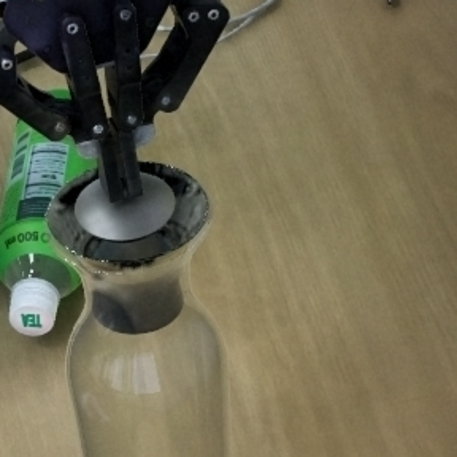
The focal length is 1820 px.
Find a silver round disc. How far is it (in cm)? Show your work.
Pixel: (145, 221)
Endpoints: (76, 216), (175, 201)
Span in the image = √((175 − 76)² + (216 − 201)²) = 100 px
True span ≈ 5.0 cm
Distance from the camera = focal length × true span / span in the image = 1820 × 5.0 / 100 = 91.0 cm
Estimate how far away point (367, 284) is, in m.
1.22
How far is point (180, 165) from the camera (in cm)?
133.4
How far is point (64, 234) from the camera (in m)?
0.92
